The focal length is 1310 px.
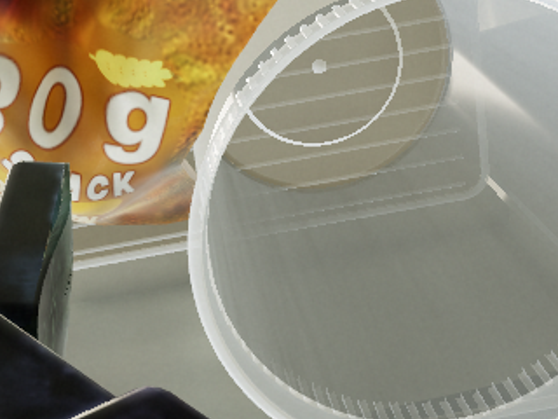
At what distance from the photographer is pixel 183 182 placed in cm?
36.6

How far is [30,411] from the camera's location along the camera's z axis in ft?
0.331

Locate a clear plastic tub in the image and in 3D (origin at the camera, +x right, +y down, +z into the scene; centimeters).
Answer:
[520,157], at (6.7, -1.5, 37.9)

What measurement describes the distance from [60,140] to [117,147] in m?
0.015

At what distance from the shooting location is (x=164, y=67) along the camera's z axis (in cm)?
31.9

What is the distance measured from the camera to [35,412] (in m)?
0.101

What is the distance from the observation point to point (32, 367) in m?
0.107

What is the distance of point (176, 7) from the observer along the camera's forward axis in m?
0.323

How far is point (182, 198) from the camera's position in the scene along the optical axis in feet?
1.257

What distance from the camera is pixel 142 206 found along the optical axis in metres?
0.377

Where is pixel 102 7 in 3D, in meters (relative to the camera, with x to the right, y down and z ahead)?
(-0.046, -0.052, 0.336)

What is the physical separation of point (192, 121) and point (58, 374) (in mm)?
218

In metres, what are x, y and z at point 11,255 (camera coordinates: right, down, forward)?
(-0.027, 0.005, 0.129)
